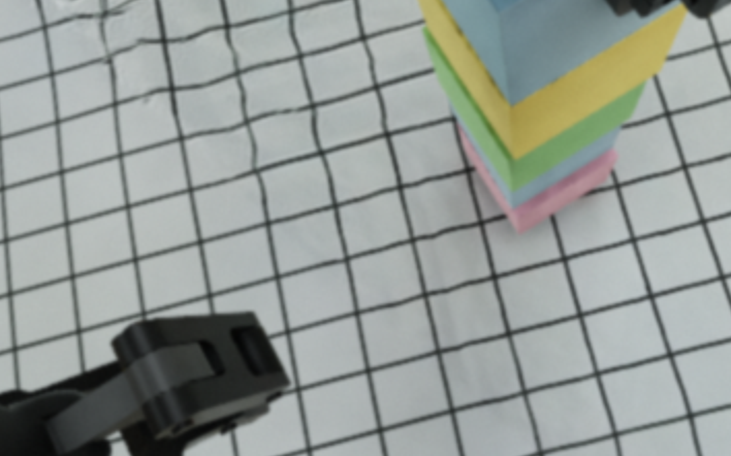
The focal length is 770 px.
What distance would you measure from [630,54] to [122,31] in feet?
1.445

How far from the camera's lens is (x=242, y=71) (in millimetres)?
568

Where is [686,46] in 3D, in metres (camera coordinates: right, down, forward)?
(0.225, -0.127, 0.502)

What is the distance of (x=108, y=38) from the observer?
59.4 centimetres

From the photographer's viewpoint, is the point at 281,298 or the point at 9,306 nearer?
the point at 281,298

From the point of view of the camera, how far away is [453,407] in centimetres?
50.0

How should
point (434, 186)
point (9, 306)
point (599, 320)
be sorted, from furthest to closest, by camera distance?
point (9, 306), point (434, 186), point (599, 320)

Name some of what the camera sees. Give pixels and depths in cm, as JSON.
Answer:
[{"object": "pink foam cube", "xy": [539, 207], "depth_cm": 44.7}]

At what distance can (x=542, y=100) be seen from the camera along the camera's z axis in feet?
0.811

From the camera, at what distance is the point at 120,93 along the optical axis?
58.4 cm

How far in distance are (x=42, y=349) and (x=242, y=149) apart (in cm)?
19.0

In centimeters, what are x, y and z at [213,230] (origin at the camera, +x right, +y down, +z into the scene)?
(-10.2, 0.0, 55.4)

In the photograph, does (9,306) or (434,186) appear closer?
(434,186)

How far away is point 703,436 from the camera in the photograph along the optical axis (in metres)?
0.464

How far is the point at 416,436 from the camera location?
0.503 metres

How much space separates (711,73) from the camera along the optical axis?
1.627ft

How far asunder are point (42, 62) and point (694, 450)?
53.4cm

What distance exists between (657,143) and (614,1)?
13.47 inches
